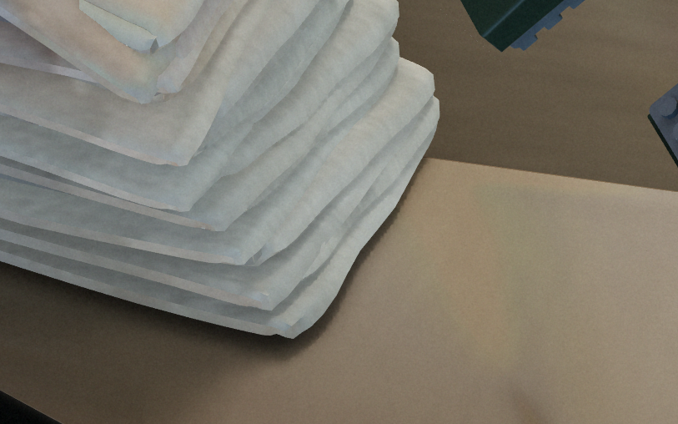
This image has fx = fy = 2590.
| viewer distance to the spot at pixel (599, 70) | 233.0 cm |
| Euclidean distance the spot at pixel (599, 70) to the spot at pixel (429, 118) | 156.2 cm |
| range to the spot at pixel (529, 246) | 76.2 cm |
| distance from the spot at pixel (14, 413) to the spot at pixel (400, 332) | 27.3 cm |
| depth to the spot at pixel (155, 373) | 67.1 cm |
